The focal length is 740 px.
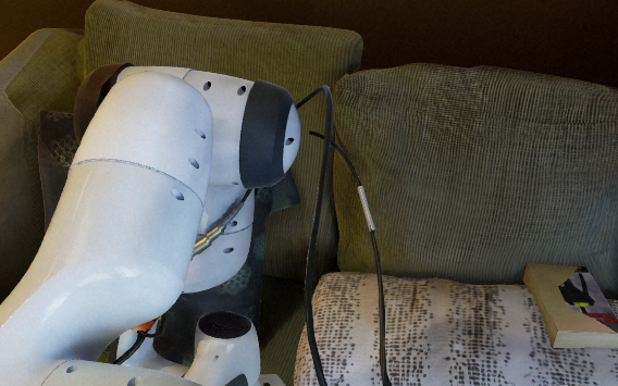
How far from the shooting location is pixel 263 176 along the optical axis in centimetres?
69.0

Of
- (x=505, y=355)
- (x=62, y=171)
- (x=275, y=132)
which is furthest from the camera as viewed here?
(x=62, y=171)

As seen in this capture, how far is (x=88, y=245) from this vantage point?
1.699 feet

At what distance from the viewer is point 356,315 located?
1.226 m

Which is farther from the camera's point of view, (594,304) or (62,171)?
(62,171)

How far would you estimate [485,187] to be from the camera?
4.045 feet

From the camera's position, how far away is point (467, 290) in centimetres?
123.8

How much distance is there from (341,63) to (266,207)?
0.963 feet

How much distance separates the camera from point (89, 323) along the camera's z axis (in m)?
0.536

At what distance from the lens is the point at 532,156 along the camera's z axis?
1.195 meters

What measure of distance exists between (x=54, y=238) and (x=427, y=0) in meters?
1.205

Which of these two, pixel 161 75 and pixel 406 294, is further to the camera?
pixel 406 294

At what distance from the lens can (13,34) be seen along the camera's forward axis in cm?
205.5

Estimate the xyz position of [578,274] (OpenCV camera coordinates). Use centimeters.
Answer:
(44.9, 13.6, 124.1)

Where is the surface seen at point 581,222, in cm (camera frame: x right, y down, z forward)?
(44.4, 4.8, 121.4)

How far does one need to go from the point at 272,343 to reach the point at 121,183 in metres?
0.908

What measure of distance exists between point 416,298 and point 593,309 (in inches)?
10.84

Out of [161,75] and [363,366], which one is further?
[363,366]

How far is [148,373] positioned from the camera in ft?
1.616

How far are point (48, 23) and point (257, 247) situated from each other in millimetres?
1038

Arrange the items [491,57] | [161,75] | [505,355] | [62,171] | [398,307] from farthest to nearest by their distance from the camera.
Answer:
1. [491,57]
2. [62,171]
3. [398,307]
4. [505,355]
5. [161,75]

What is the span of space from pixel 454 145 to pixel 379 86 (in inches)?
6.64

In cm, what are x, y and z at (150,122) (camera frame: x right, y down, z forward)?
(-12.2, -5.4, 56.9)
